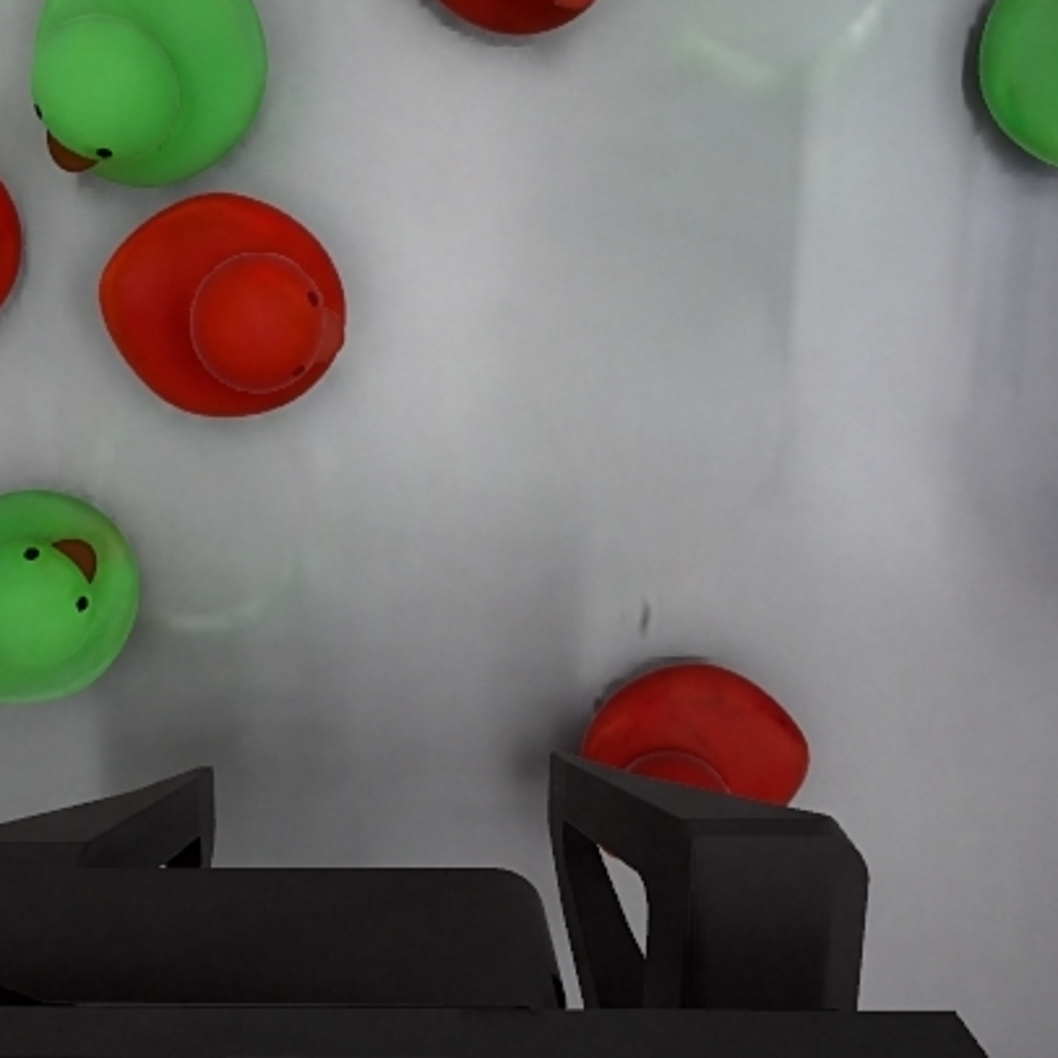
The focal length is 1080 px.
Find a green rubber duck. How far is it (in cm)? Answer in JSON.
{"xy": [32, 600], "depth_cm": 21.6}
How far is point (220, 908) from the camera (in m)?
0.114
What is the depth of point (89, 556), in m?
0.226
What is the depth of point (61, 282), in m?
0.246
